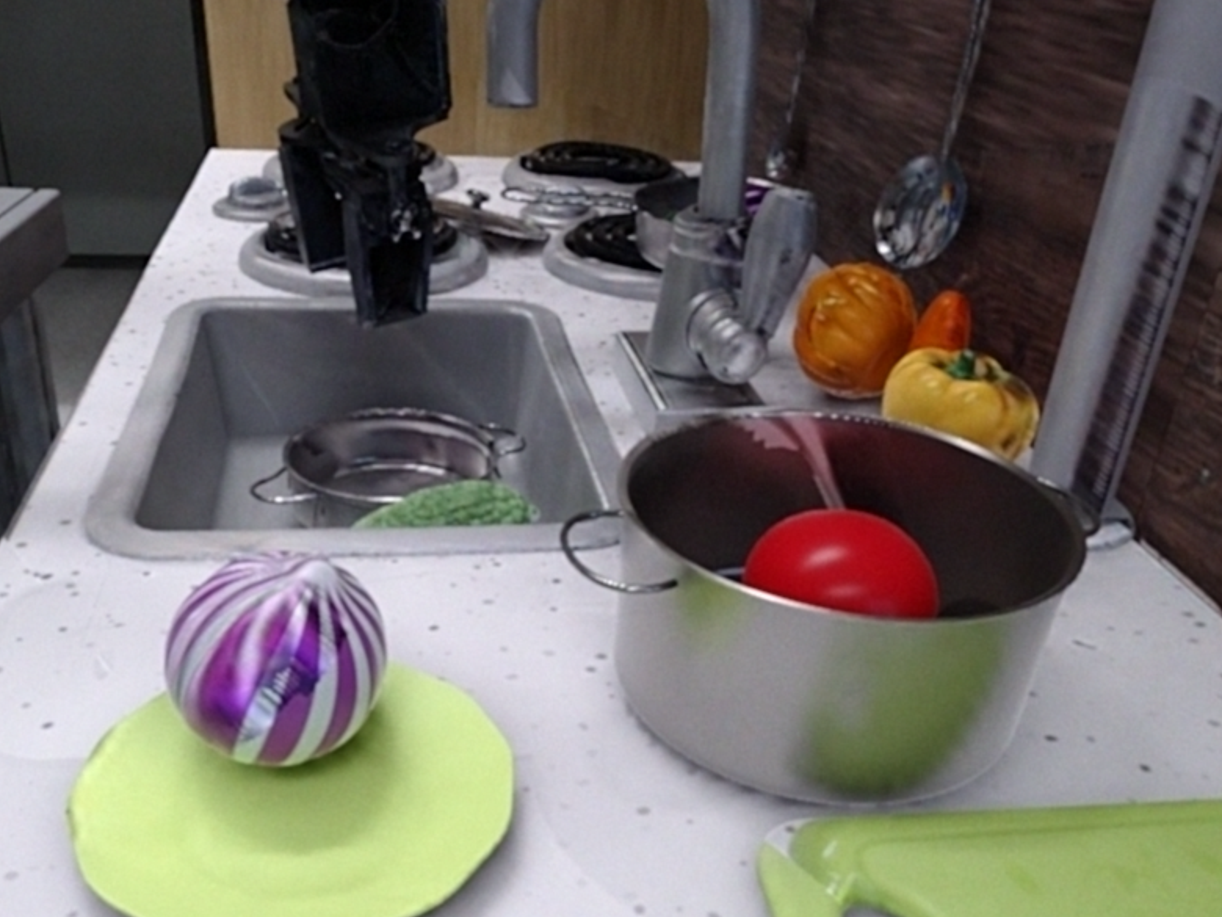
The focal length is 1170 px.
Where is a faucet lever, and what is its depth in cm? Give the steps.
Pixel: (763, 290)
Edge pixels: (756, 330), (796, 189)
Apparent size = sqrt((796 - 756)^2 + (330 - 189)^2) = 147 px
Actual size ≈ 5.0 cm
Depth = focal length * actual size / apparent size = 1170 * 5.0 / 147 = 39.8 cm
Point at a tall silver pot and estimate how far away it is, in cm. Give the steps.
Pixel: (849, 712)
Edge pixels: (611, 509), (1030, 686)
Apparent size = sqrt((1030 - 611)^2 + (686 - 509)^2) = 455 px
Actual size ≈ 10.7 cm
Depth = focal length * actual size / apparent size = 1170 * 10.7 / 455 = 27.5 cm
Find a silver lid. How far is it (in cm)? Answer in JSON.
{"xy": [480, 218], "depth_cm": 65.2}
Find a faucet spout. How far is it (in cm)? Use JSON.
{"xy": [732, 129], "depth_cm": 43.0}
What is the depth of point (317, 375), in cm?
57.5
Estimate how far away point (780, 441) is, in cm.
34.3
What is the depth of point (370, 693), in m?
0.261
